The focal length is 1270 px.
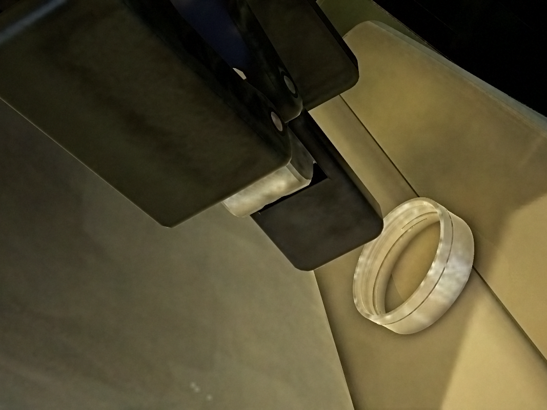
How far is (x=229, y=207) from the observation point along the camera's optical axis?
0.244 metres

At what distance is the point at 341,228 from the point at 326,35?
0.194 feet

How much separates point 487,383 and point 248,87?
10.0cm

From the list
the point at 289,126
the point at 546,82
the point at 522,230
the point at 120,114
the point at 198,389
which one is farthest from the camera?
the point at 546,82

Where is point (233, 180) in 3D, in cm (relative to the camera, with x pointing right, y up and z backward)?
(-0.7, 0.4, -22.1)

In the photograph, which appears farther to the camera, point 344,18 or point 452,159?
point 344,18

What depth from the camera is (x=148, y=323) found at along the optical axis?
0.279 meters

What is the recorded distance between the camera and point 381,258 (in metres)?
0.329

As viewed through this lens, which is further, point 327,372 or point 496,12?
point 496,12

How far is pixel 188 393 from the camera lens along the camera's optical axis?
0.267 m

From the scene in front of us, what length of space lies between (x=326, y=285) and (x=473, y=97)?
66mm

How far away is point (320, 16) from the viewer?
0.985 feet

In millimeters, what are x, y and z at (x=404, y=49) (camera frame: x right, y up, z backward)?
(41, 49, -397)

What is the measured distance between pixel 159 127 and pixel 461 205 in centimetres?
13.4

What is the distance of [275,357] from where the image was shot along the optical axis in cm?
30.5

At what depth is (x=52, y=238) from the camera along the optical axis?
28.0cm

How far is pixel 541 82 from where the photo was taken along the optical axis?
2.929 feet

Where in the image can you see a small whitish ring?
(413, 231)
